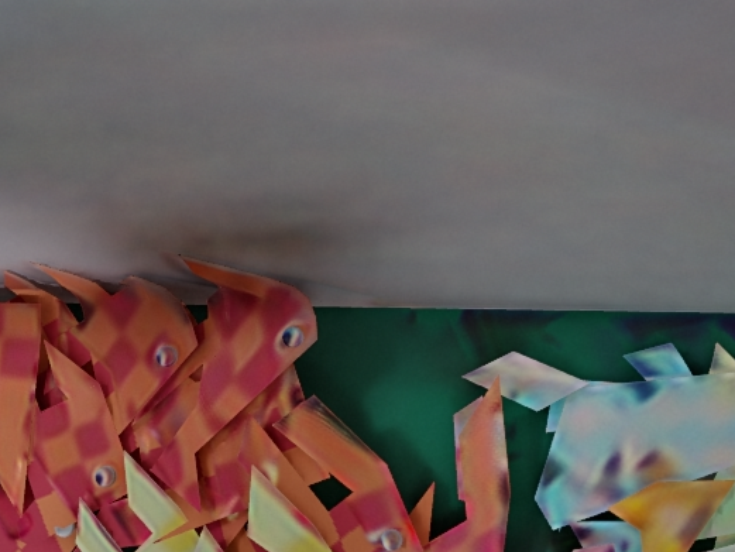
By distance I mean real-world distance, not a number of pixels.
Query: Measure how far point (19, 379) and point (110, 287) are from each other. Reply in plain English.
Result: About 0.07 m.
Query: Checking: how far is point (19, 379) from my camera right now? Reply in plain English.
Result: Maybe 1.32 m.
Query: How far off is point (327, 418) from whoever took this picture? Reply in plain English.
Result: Roughly 1.30 m from the viewpoint.
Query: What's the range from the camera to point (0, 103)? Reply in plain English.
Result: I'd say 1.09 m.
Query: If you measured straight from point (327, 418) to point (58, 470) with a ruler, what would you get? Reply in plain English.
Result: approx 0.15 m
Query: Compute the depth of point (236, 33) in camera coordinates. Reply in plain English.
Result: Point (236, 33) sits about 1.01 m away.
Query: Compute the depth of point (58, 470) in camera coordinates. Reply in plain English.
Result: Maybe 1.31 m.
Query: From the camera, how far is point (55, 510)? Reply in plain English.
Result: Approximately 1.31 m.
